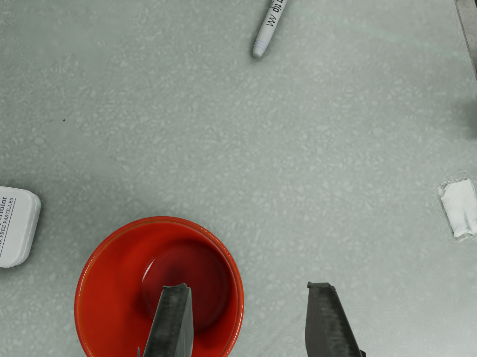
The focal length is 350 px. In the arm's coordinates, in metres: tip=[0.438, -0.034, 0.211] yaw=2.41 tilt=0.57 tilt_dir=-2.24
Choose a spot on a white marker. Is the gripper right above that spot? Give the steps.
White marker: pixel (259, 50)
Where the gripper would land: (251, 274)
Error right in the image ≈ 0.009 m
Error up in the image ≈ 0.180 m
Image right, in the arm's axes = (cos(yaw), sin(yaw)) = (cos(2.41), sin(2.41)) = (-0.744, 0.668)
Image up, in the arm's axes = (-sin(yaw), cos(yaw)) = (-0.668, -0.744)
Move = error right × image right + error up × image up = 0.009 × (-0.744, 0.668) + 0.180 × (-0.668, -0.744) = (-0.127, -0.128) m
Goal = tip + move = (0.438, -0.034) + (-0.127, -0.128) = (0.311, -0.162) m
Distance to move = √((-0.127)² + (-0.128)²) = 0.180 m
Lined up (within 0.02 m)? 0.180 ≥ 0.02, so no
